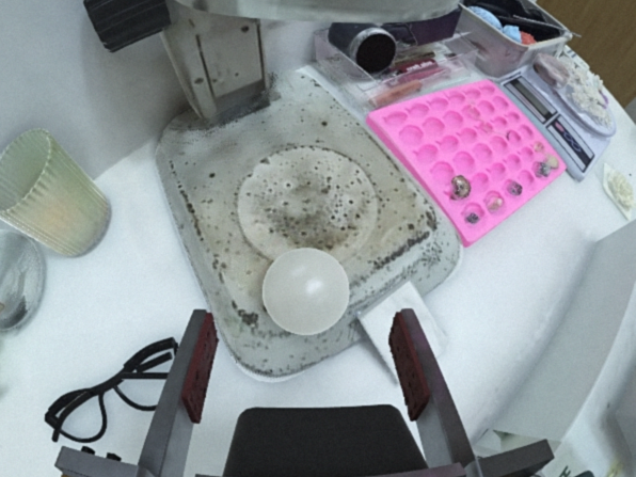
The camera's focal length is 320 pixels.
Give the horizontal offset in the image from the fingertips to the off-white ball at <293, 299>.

0.4 centimeters left

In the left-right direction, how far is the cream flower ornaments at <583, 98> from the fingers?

35.3 centimeters right

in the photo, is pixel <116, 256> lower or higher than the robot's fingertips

higher

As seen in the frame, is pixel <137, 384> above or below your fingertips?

below

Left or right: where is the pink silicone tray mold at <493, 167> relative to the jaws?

right

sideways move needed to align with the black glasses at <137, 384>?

11.0 centimeters left

